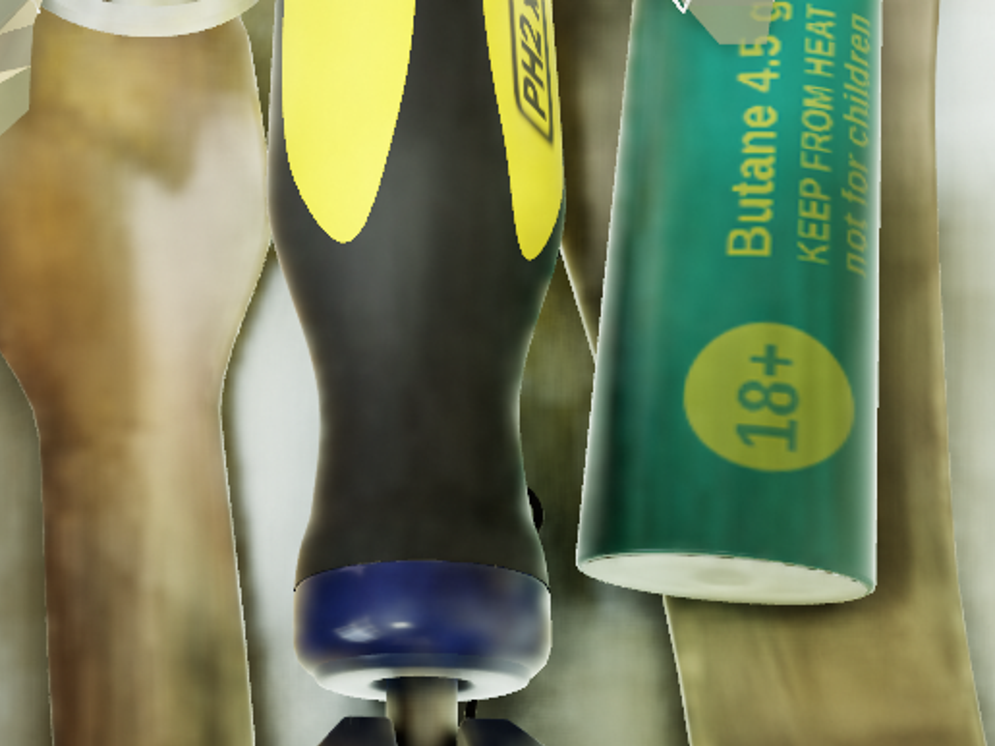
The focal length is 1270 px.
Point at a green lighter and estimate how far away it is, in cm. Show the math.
Position in the image: (766, 163)
Endpoints: (603, 300), (878, 303)
Size in the image = √((878 - 603)² + (303 - 300)²) = 275 px
Physical size ≈ 2.4 cm
Distance = focal length × physical size / size in the image = 1270 × 2.4 / 275 = 11.1 cm
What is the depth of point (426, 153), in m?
0.110
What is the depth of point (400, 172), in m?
0.111
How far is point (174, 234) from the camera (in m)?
0.150
